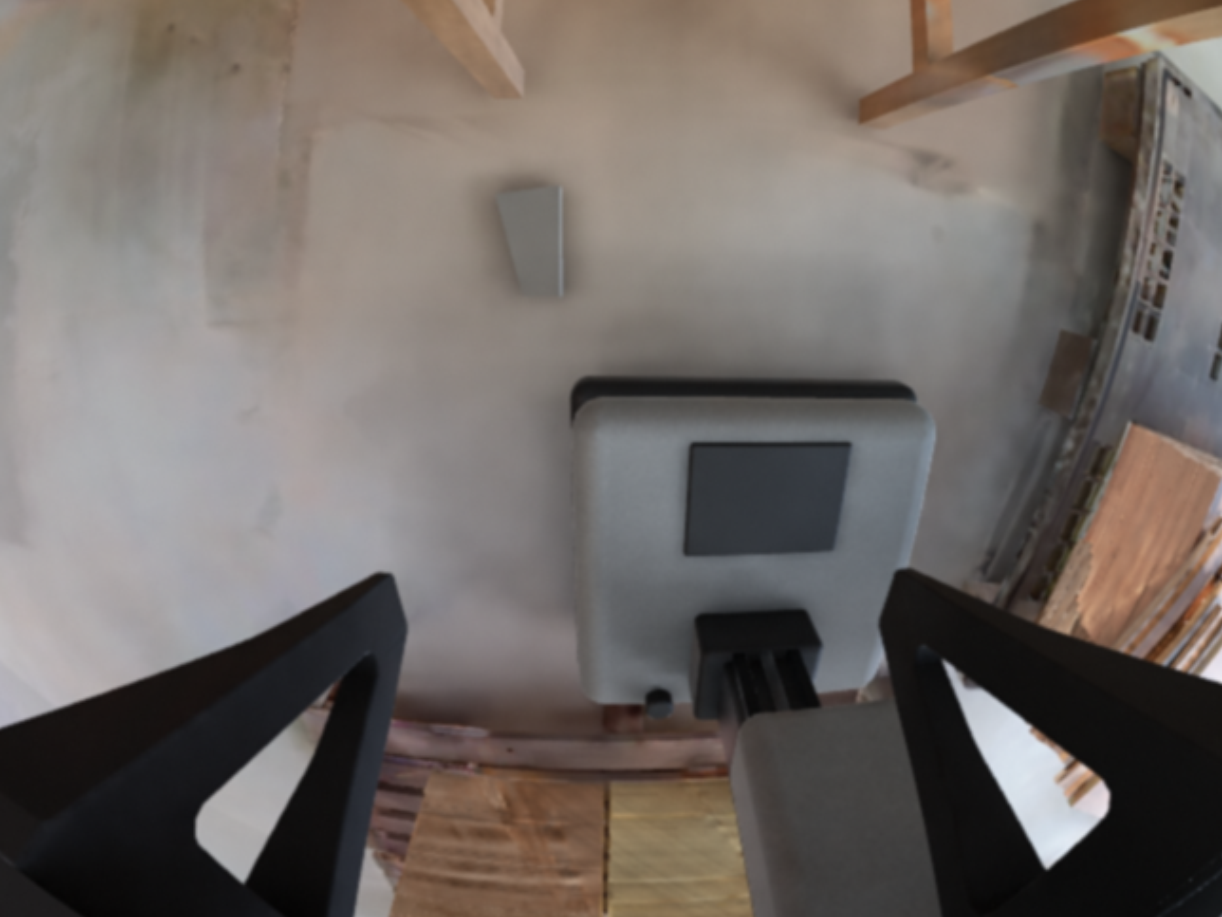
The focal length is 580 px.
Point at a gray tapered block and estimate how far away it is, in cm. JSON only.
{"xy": [539, 223], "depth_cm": 73.5}
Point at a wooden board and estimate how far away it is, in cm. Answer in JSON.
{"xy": [1205, 562], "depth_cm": 47.7}
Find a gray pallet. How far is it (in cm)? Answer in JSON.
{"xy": [1183, 342], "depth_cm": 67.3}
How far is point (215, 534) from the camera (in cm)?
91.8
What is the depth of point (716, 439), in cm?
66.1
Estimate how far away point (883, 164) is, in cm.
74.0
